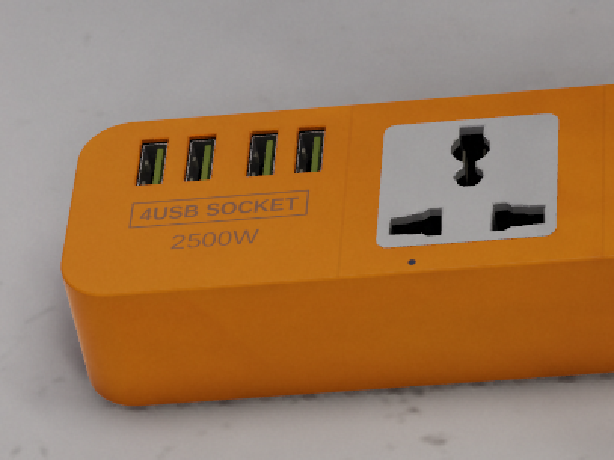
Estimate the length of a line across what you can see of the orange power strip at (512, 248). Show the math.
True size ≈ 5.8 cm
Edge pixels: (500, 93), (522, 378)
Apparent size = √((522 − 500)² + (378 − 93)²) = 286 px
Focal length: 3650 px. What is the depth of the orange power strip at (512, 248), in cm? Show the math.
Distance from the camera = focal length × true size ÷ apparent size = 3650 × 5.8 ÷ 286 = 74.0 cm
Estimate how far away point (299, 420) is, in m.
0.707
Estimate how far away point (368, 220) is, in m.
0.700
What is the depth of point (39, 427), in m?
0.714
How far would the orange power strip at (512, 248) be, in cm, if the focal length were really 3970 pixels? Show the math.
Distance from the camera = focal length × true size ÷ apparent size = 3970 × 5.8 ÷ 286 = 80.5 cm
